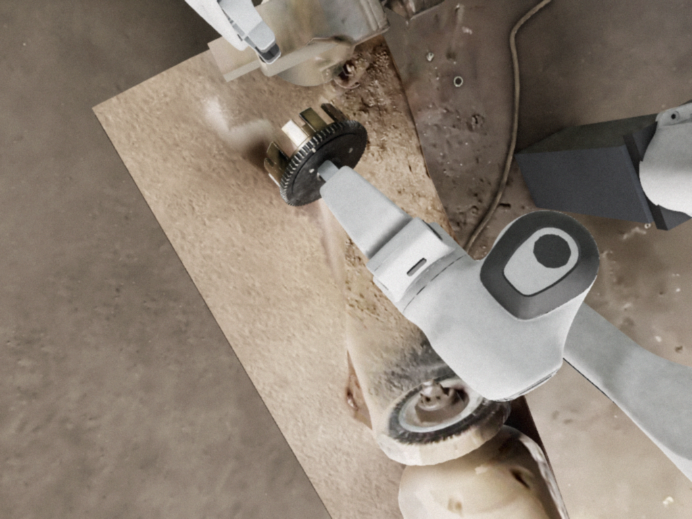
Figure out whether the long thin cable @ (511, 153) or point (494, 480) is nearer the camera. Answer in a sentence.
Of point (494, 480) and the long thin cable @ (511, 153), the camera is closer to point (494, 480).
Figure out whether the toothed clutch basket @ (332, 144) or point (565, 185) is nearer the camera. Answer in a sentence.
Of point (565, 185) and the toothed clutch basket @ (332, 144), the camera is closer to the toothed clutch basket @ (332, 144).
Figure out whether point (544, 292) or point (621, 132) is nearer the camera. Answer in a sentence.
Of point (621, 132) and point (544, 292), the camera is closer to point (544, 292).
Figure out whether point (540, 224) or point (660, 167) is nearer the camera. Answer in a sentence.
Of point (660, 167) and point (540, 224), the camera is closer to point (540, 224).
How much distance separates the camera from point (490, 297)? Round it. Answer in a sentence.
The range from the camera to point (490, 297) is 47 cm.
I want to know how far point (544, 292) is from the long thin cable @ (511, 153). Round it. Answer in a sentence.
The actual distance between point (544, 292) and the long thin cable @ (511, 153) is close to 85 cm.
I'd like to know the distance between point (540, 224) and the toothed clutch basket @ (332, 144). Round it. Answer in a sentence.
The real-world distance between point (540, 224) and the toothed clutch basket @ (332, 144) is approximately 22 cm.
